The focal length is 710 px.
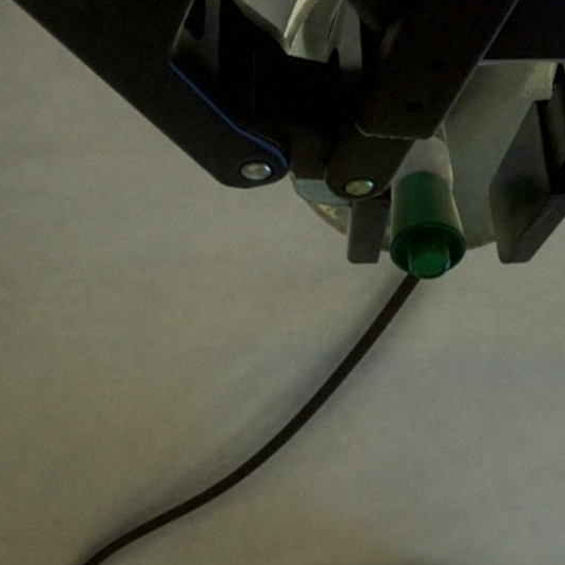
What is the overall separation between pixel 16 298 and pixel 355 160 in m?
0.245

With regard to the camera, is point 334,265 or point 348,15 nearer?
point 348,15

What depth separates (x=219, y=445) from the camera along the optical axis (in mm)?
368

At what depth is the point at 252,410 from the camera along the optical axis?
0.356 meters

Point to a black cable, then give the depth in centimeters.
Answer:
(279,441), 33.3 centimeters

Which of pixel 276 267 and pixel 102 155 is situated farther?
pixel 276 267

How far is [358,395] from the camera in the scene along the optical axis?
13.81 inches

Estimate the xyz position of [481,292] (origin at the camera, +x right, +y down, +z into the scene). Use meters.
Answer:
(0.091, 0.005, 0.319)

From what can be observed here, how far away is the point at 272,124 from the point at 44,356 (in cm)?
25.7

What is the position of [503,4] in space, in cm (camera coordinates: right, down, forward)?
(2.5, -3.1, 7.8)

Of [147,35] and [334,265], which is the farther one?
[334,265]

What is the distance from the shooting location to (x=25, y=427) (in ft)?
1.188

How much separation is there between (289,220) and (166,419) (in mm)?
127

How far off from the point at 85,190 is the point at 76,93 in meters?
0.040

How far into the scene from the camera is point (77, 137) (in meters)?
0.284

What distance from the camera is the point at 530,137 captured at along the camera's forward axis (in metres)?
0.143

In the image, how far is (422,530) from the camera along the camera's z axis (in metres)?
0.402

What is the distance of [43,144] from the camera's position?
0.285m
